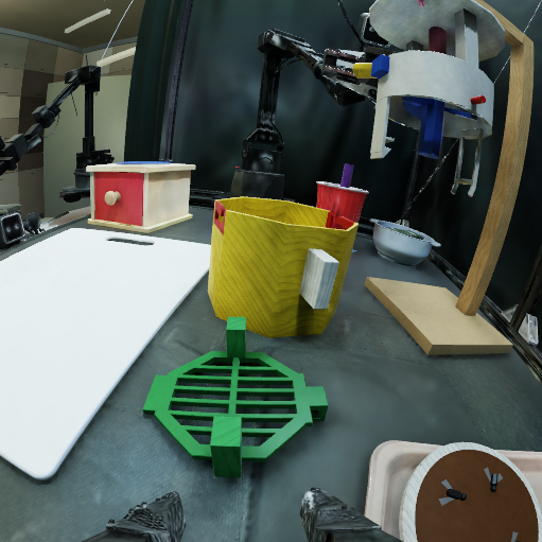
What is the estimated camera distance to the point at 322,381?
7.62 inches

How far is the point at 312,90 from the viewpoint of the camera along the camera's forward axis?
828 millimetres

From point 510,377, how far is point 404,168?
72.7 cm

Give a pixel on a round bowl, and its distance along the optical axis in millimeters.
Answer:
[382, 237], 515 millimeters

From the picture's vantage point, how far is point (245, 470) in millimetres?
121

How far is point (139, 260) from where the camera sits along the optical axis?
332 millimetres

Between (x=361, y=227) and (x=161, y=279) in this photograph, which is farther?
(x=361, y=227)

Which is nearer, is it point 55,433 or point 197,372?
point 55,433

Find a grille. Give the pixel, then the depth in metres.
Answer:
(223, 450), 0.102 metres

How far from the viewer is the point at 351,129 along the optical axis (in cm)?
79.1

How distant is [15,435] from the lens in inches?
3.77

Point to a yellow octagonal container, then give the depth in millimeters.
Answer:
(274, 286), 218 millimeters

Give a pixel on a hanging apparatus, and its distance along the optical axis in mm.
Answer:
(437, 35), 192 mm

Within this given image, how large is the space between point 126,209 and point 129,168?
0.237 ft

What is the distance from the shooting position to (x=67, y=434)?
0.358 feet

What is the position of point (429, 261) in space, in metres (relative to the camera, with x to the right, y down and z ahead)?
(0.347, -0.030, 0.601)

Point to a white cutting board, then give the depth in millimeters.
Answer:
[85,297], 235 millimeters

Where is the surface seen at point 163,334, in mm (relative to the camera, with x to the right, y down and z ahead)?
(-82, 47, 215)

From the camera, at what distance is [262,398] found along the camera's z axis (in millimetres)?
170

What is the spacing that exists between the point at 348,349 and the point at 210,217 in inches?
18.00

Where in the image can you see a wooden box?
(132, 186)

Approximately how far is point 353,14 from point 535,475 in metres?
1.060

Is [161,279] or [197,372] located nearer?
[197,372]
